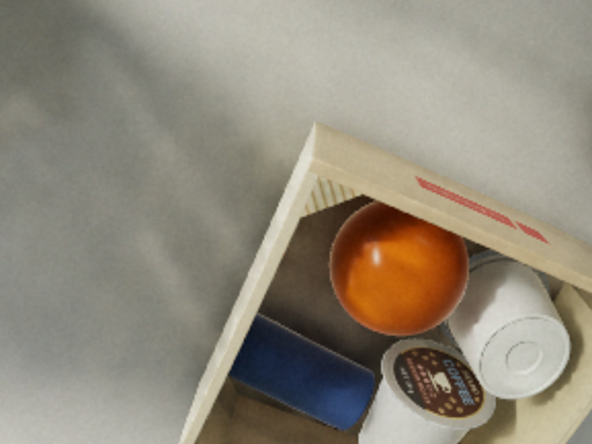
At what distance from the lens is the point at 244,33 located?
216 millimetres

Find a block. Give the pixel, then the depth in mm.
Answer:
[330,400], 229 mm

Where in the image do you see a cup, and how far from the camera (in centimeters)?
(447,393), 22.2 centimeters

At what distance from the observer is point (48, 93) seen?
8.92 inches

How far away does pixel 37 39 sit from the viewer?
0.22 metres

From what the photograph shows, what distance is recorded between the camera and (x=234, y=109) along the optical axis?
0.741 ft

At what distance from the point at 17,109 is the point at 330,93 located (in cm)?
13.1

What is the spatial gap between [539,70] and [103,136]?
0.18 metres

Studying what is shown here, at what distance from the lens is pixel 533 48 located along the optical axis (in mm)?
212

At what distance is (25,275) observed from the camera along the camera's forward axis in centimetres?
25.5

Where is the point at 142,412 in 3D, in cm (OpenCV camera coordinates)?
(-7.4, 9.4, 27.6)

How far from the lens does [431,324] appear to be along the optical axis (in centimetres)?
19.9

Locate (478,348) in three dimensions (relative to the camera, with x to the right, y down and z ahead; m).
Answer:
(0.065, 0.045, 0.201)

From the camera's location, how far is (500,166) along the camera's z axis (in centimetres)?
22.8
